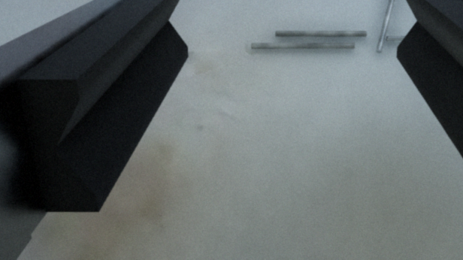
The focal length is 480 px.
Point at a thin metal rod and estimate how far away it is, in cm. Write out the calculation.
Location: (347, 34)
Edges: (275, 33), (366, 33)
Size in pixels = 366 - 275 = 91 px
Real size ≈ 4.4 cm
Distance from the camera = focal length * real size / size in pixels = 480 * 4.4 / 91 = 23.2 cm
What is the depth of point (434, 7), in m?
0.10
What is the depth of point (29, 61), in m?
0.06
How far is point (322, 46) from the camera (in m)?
0.23
